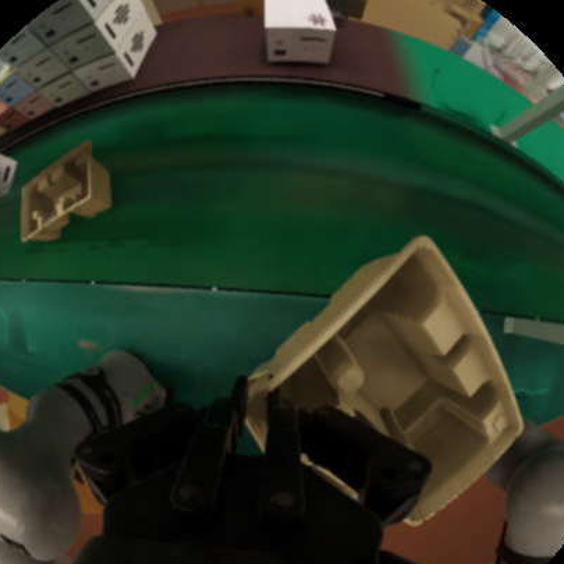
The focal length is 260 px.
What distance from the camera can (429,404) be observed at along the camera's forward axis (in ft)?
0.700

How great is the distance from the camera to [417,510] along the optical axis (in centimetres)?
15.3

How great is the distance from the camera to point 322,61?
0.460 metres

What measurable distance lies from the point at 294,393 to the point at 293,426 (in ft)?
0.332

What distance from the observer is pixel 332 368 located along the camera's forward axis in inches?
6.01

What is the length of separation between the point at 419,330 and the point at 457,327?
0.090ft

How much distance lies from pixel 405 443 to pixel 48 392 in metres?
0.411

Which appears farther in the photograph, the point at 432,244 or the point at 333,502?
the point at 432,244

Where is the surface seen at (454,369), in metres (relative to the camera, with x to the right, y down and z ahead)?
(0.122, 0.057, 0.146)

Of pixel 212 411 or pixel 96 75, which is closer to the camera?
pixel 212 411

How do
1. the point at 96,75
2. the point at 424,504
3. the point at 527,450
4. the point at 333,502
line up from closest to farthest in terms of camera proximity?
1. the point at 333,502
2. the point at 424,504
3. the point at 527,450
4. the point at 96,75

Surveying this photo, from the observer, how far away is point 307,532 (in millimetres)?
43

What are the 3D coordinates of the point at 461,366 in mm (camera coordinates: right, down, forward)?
(129, 56, 146)

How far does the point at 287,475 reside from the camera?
6.0 centimetres

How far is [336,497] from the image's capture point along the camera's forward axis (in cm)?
5.6

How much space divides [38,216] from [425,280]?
25.93 inches

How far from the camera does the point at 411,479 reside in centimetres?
5.7

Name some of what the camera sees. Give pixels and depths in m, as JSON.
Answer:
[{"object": "closed white box", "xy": [110, 67], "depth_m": 0.387}, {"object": "tan tray", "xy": [39, 220], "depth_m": 0.360}]
